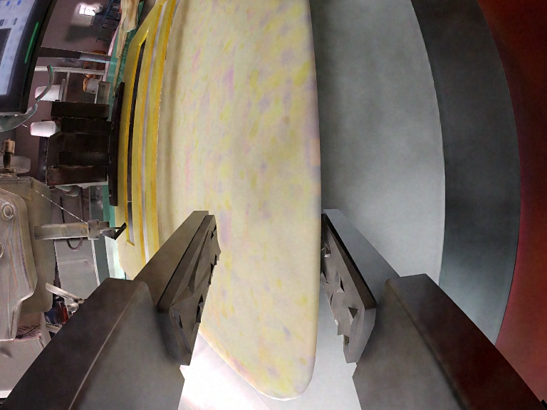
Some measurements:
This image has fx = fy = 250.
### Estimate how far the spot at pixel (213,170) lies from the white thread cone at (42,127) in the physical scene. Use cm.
94.7 cm

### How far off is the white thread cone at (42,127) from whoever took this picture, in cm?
57.1 cm

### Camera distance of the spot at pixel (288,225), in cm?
6.4 cm

